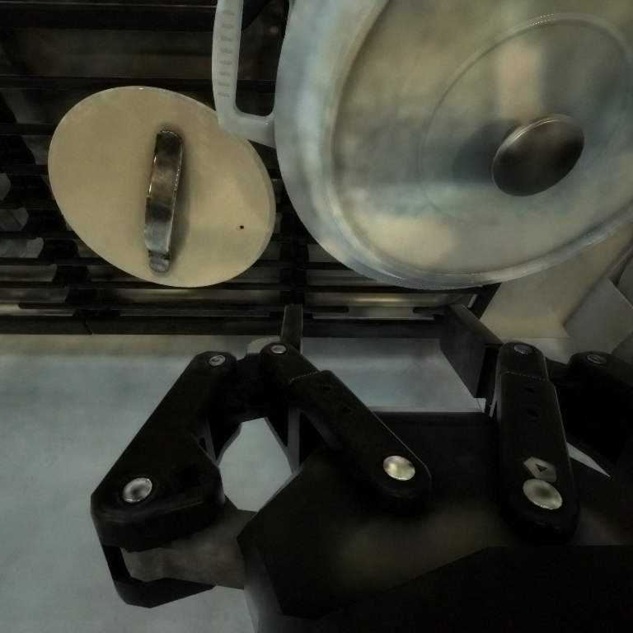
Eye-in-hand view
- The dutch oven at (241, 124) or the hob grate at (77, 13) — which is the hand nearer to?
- Closer one's the dutch oven.
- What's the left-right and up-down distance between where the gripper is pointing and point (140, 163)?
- 167 millimeters left and 54 millimeters up.
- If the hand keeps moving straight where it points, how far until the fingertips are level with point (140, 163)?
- Roughly 189 millimeters ahead of the tips.
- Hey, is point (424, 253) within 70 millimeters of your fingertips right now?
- No.
